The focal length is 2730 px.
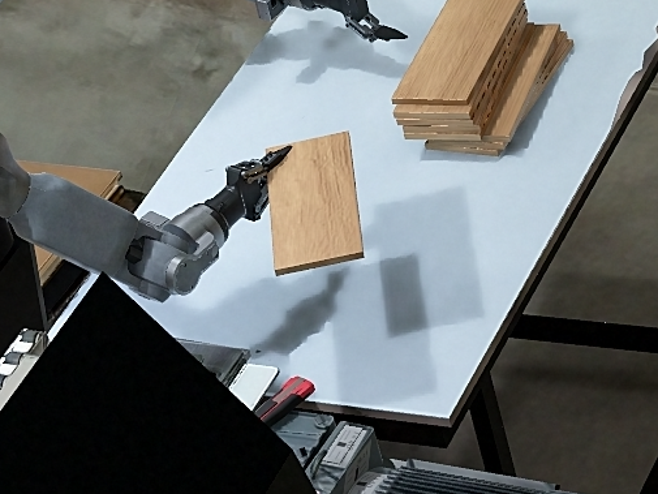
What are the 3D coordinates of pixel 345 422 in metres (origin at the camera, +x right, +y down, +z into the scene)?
(0.023, 0.238, 3.692)

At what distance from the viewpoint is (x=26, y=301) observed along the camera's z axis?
14.349ft

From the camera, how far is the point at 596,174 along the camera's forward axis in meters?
4.204

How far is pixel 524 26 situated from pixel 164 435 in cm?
162.7

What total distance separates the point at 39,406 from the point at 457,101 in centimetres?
147.3

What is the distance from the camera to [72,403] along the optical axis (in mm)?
2892

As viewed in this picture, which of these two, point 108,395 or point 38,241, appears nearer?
point 108,395

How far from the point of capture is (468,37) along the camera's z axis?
4326 mm

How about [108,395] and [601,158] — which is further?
[601,158]

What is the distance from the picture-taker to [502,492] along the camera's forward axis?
11.688 ft

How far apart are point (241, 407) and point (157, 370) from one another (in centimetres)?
11.1

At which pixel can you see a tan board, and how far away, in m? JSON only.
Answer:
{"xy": [308, 203], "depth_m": 3.894}

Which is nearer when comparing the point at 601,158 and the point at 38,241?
the point at 38,241

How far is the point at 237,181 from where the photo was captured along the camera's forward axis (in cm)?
392.7

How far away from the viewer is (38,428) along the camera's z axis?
9.363 ft

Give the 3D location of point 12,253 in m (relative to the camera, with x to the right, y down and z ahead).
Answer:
(-0.500, 0.010, 4.292)

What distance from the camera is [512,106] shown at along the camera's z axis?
13.938 ft

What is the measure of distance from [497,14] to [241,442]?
152.0 centimetres
